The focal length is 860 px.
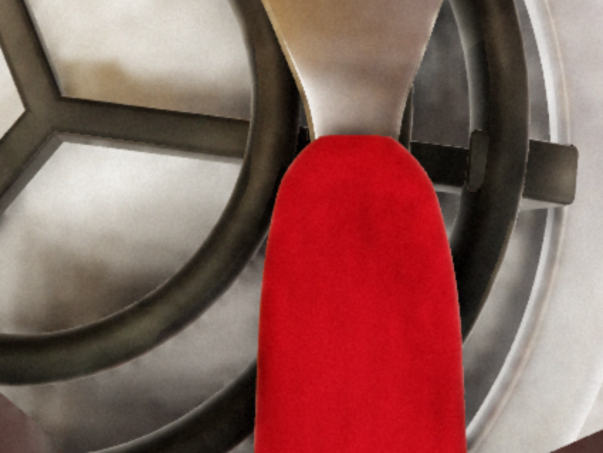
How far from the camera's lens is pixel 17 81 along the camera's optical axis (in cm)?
9.1

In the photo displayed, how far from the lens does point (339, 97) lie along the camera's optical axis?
0.267ft

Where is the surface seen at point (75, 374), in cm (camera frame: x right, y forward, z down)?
(-2.2, 8.4, 1.4)

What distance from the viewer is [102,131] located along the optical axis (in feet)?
0.299

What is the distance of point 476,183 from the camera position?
0.291ft

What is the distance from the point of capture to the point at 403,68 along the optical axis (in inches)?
3.23

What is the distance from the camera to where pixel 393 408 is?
2.94 inches

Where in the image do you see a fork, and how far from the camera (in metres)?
(390,310), 0.075 metres

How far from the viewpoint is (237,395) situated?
0.278 feet

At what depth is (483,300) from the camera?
87 mm

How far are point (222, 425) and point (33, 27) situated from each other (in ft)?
0.155

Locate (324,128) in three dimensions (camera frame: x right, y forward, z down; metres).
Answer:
(0.002, 0.081, -0.009)

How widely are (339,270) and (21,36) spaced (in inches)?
1.76

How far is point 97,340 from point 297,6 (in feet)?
0.124
